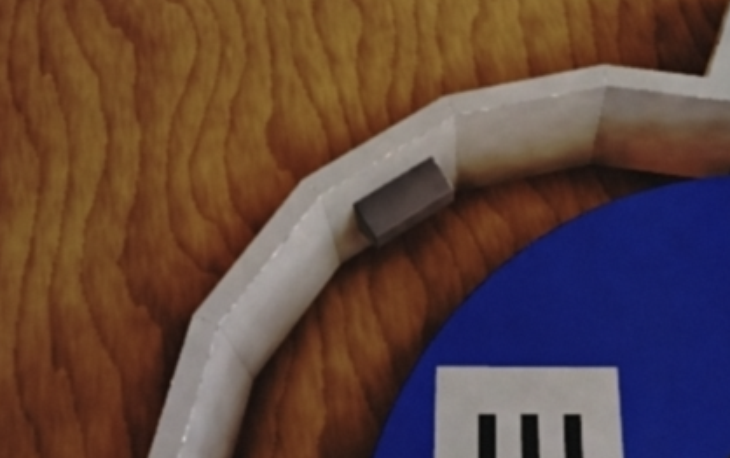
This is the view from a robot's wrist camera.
I need to know which is nearer the camera, the white collar at pixel 544,119 or pixel 680,313.
Pixel 680,313
Is pixel 170,184 set back farther from the camera than pixel 278,278?
Yes
From where this photo was taken, how far away is pixel 133,245 in centimeters?
Around 17.4 cm
Depth check: is pixel 619,76 in front of pixel 37,198 from the camera's point of view?
Yes
I want to know how far pixel 297,214 is from the camera. Report lengths in centimeters.
Around 14.5 cm
